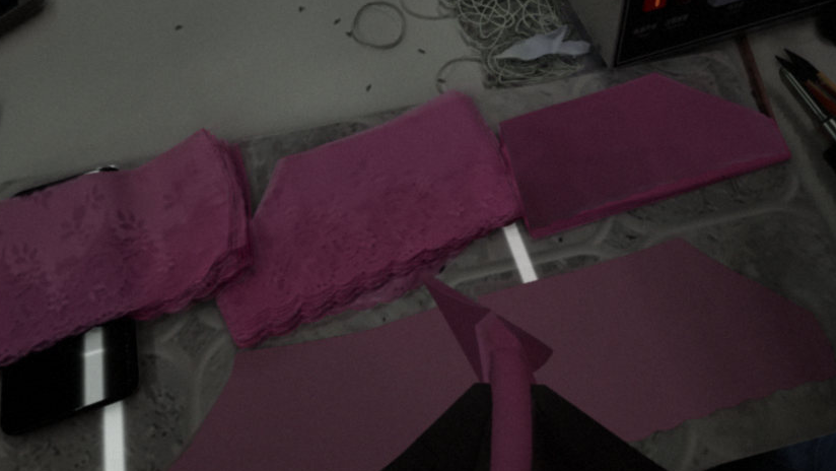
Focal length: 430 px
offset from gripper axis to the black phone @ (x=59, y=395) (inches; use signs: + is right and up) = (-10.4, -3.2)
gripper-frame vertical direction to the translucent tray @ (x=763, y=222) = up
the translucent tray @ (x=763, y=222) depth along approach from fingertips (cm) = 22.0
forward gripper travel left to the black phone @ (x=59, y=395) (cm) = 15.3
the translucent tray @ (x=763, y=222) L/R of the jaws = right
